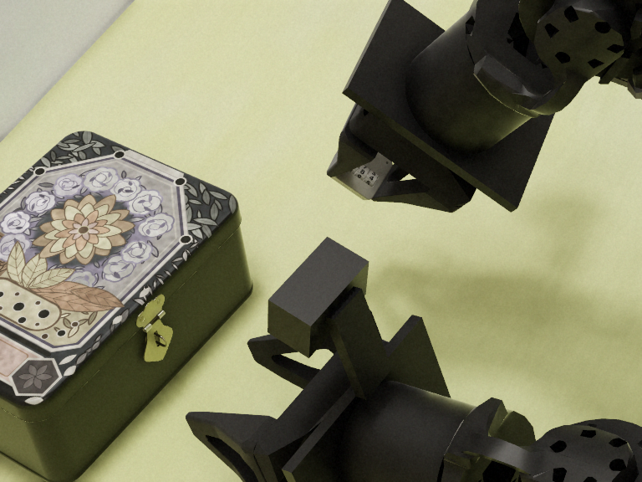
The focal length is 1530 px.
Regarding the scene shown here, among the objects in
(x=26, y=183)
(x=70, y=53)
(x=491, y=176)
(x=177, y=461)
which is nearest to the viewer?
(x=491, y=176)

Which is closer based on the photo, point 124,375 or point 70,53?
point 124,375

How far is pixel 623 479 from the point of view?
59.5cm

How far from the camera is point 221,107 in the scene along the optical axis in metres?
0.997

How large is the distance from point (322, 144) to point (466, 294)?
0.520 feet

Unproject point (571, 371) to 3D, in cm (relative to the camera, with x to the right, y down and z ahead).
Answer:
(13.3, 6.9, 81.4)

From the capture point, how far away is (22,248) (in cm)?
82.6

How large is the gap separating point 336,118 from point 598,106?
0.540 ft

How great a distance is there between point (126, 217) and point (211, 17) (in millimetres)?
275

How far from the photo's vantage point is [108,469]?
2.633 feet

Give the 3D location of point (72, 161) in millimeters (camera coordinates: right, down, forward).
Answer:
(-141, -45, 870)

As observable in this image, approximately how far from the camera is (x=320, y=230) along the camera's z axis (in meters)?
0.908

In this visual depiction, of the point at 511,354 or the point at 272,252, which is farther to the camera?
the point at 272,252

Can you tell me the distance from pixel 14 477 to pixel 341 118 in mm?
317

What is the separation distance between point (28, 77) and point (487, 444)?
1.664 ft

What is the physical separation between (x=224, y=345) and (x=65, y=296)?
10.2 centimetres

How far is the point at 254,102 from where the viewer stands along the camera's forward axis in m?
0.997

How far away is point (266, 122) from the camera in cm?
98.2

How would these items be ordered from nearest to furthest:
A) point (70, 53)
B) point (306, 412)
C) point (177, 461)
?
point (306, 412)
point (177, 461)
point (70, 53)

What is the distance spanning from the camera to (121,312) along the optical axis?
0.785 m

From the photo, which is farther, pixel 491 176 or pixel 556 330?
pixel 556 330

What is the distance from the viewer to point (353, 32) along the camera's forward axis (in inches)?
40.83

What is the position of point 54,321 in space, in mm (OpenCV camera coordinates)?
(-136, 41, 785)
